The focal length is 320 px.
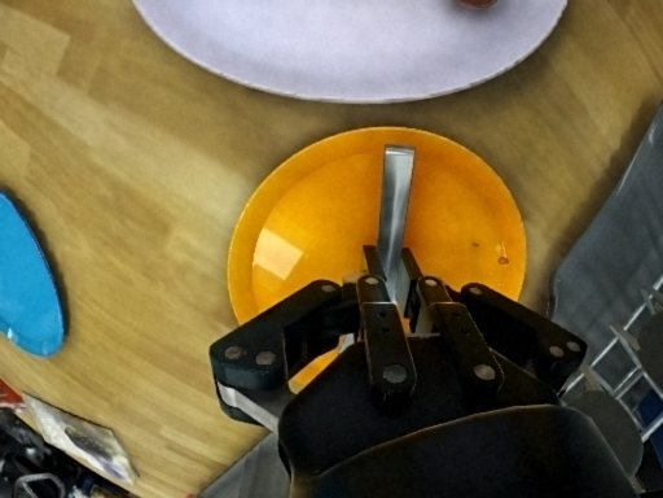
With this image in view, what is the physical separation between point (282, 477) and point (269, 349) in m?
0.185

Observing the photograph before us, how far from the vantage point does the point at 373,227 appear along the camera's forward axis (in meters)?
0.169

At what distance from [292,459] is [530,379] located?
0.071m

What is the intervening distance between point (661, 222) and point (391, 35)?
0.226m

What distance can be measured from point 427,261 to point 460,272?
23 mm

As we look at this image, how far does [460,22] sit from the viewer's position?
12.5 cm

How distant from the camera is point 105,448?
0.925 ft

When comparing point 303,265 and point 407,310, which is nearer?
point 407,310

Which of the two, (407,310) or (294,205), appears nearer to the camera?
(407,310)

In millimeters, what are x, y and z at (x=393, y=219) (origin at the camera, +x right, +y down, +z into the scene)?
(30, -14, 152)

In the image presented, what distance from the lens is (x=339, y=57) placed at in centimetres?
13.5

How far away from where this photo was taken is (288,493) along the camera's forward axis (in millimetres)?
188

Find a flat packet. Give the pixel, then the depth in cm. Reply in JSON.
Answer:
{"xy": [49, 426], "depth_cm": 28.7}

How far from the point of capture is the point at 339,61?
0.136 metres

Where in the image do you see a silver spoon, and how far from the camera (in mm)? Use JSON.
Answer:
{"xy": [398, 158], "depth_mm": 135}

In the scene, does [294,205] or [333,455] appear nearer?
[333,455]

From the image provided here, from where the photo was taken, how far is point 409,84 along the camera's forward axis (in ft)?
0.432

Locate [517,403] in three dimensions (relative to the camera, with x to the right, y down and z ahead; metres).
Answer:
(0.050, 0.042, 0.070)

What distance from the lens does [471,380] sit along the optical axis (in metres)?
0.073
